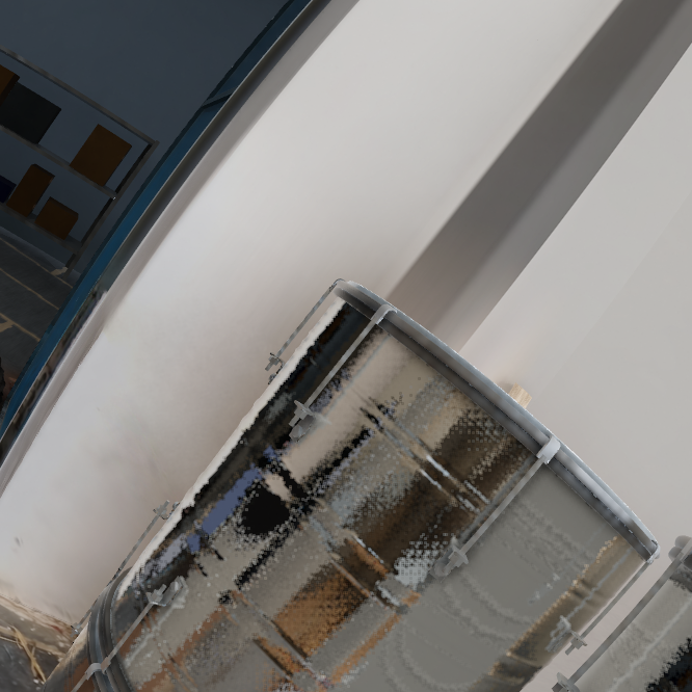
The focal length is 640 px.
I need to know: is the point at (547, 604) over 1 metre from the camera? no
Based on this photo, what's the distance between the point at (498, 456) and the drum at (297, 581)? 0.19 metres
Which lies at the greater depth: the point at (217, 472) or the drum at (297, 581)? the point at (217, 472)
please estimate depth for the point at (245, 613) 0.49 metres
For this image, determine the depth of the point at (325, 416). 0.52 metres
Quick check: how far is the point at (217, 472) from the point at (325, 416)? 0.14 metres
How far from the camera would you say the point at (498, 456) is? 0.46 metres
